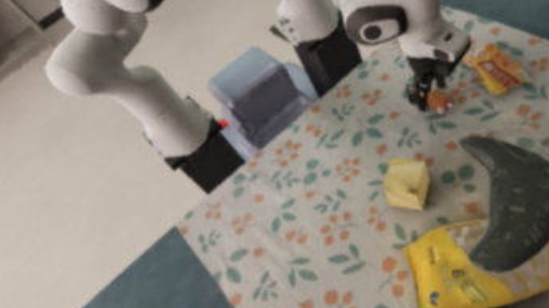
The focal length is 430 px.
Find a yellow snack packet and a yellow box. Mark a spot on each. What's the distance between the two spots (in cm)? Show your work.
Yellow snack packet: at (493, 59), depth: about 98.7 cm
Yellow box: at (414, 182), depth: about 79.5 cm
Offset across the image: about 34.1 cm
Depth offset = 98.7 - 79.5 = 19.2 cm
Distance = sqrt(offset across the image^2 + depth offset^2) = sqrt(34.1^2 + 19.2^2) = 39.1 cm
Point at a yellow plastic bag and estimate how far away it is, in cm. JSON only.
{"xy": [449, 297], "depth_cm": 68.0}
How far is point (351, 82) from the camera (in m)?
1.116
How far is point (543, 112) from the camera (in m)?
0.881
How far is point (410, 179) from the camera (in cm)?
80.1
